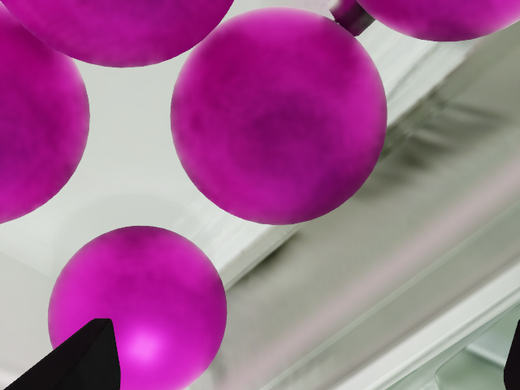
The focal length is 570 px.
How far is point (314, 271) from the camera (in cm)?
18.3
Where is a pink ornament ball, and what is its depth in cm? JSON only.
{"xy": [279, 146], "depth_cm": 12.3}
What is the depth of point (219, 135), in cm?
12.6
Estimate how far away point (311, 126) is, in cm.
12.3
